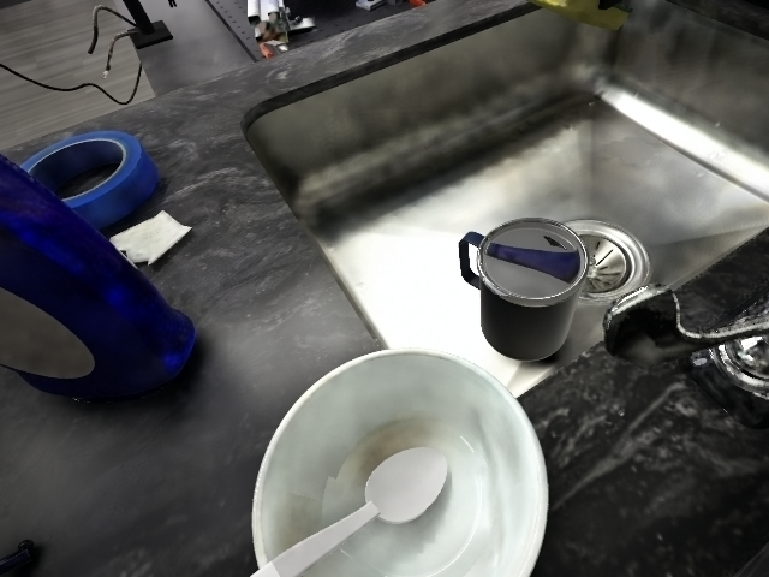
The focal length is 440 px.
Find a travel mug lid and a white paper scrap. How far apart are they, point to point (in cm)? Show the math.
Travel mug lid: at (531, 265), depth ≈ 36.5 cm
White paper scrap: at (161, 231), depth ≈ 34.6 cm
Gap in the image plane ≈ 29.3 cm
Depth gap = 36.5 − 34.6 = 1.9 cm
Total distance = √(gap in the image plane² + depth gap²) = √(29.3² + 1.9²) = 29.4 cm
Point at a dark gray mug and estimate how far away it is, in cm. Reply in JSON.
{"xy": [532, 340], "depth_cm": 38.8}
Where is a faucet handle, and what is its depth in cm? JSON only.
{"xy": [643, 325], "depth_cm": 16.2}
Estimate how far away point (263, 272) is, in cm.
31.7
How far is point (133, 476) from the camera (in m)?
0.237
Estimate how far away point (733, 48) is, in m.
0.520
